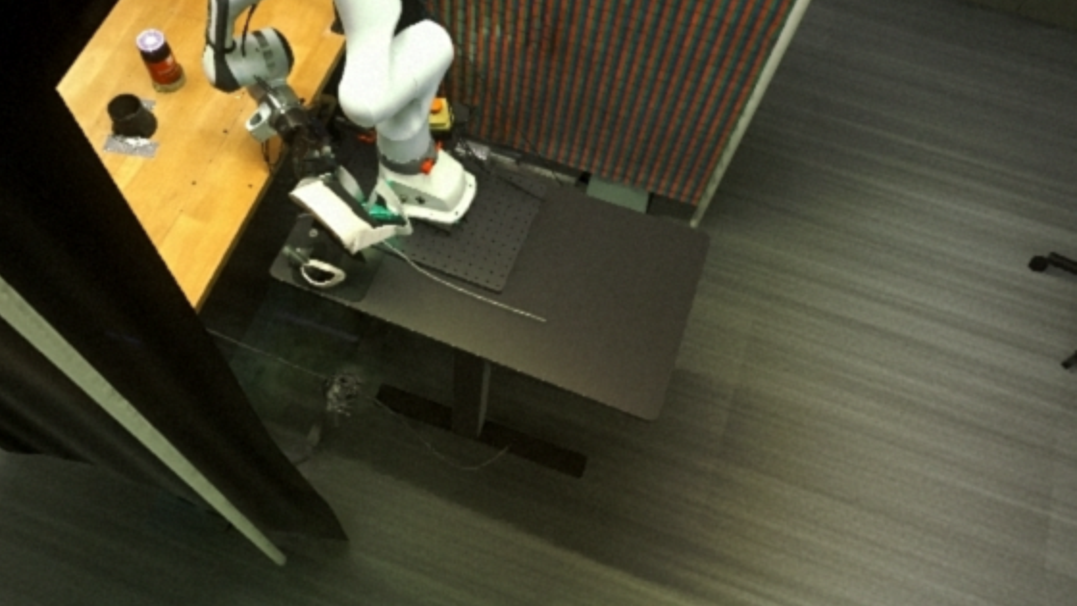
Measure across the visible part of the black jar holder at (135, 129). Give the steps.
Actual size ≈ 13.8 cm
Edge pixels: (129, 155), (137, 96)
Apparent size = √((137 − 129)² + (155 − 96)²) = 60 px
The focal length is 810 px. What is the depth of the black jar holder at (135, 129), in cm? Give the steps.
Distance = focal length × actual size ÷ apparent size = 810 × 13.8 ÷ 60 = 186.3 cm
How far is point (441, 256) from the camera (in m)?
1.818
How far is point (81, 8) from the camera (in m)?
2.357
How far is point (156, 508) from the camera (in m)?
2.457
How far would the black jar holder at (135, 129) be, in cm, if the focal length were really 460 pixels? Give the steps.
Distance = focal length × actual size ÷ apparent size = 460 × 13.8 ÷ 60 = 105.8 cm
